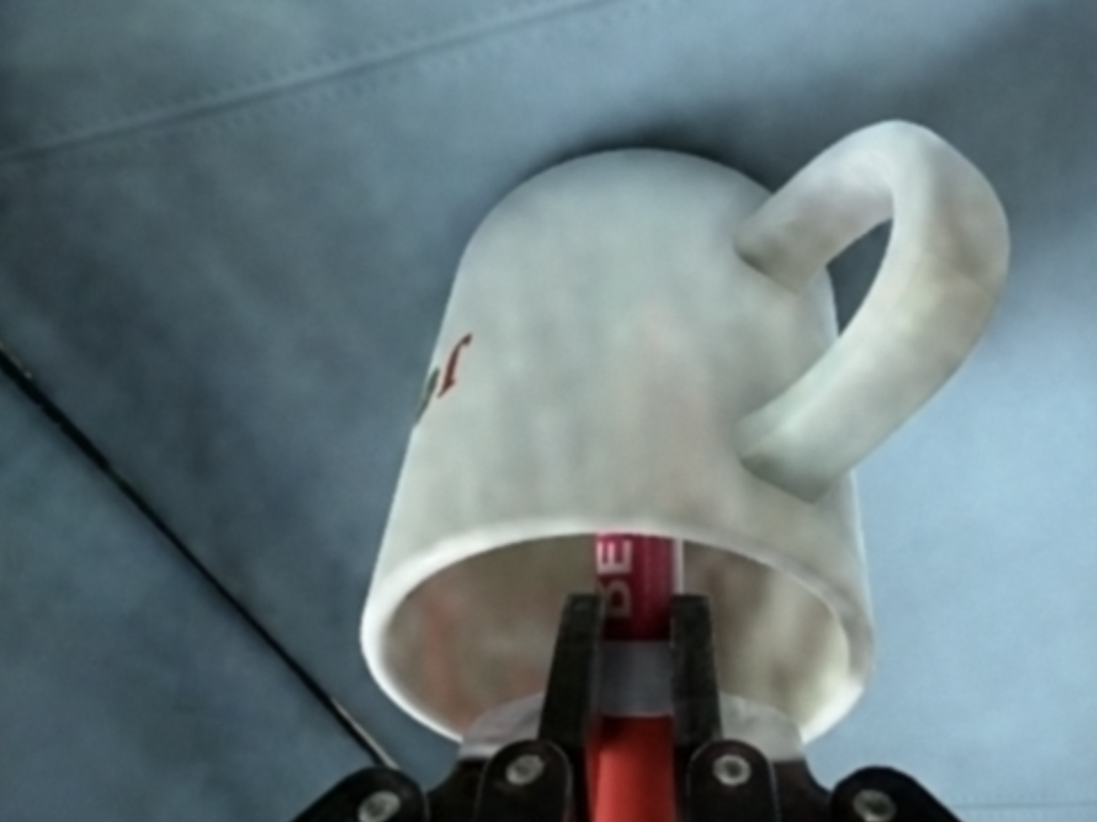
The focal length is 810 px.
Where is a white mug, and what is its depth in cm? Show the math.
Location: (665, 303)
Edge pixels: (433, 360), (856, 481)
Span in pixels = sqrt((856 - 433)^2 + (481 - 360)^2) = 440 px
Actual span: about 8.2 cm
Distance from the camera = focal length * actual span / span in pixels = 810 * 8.2 / 440 = 15.1 cm
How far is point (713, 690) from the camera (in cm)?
12.9
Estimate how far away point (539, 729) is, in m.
0.121
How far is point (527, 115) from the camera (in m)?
0.179
